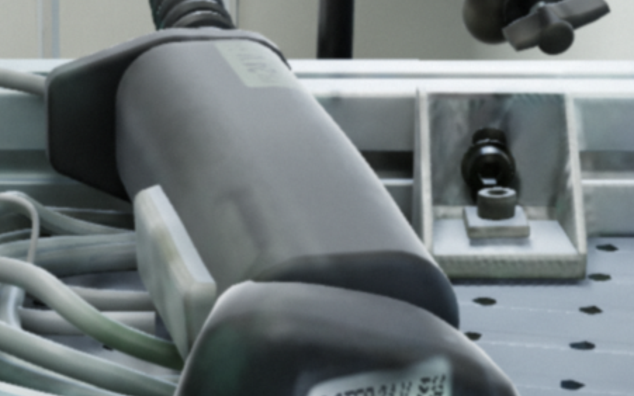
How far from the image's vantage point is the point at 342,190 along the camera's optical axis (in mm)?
393

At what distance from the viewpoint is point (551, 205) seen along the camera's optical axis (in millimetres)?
541

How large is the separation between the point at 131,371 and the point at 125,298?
0.222 feet

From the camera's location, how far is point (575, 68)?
0.567 meters

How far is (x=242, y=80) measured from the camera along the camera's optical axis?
45.7 cm

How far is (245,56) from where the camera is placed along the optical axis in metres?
0.475

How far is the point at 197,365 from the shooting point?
34.8 cm

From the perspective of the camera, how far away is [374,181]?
0.405 meters

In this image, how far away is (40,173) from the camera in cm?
55.3

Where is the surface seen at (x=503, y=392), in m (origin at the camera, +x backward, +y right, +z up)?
(-0.358, 0.032, -0.033)

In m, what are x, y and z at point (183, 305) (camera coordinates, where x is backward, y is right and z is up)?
(-0.377, -0.024, -0.019)

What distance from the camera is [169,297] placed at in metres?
0.394

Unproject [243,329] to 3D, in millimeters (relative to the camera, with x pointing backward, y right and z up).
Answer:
(-346, -12, -21)
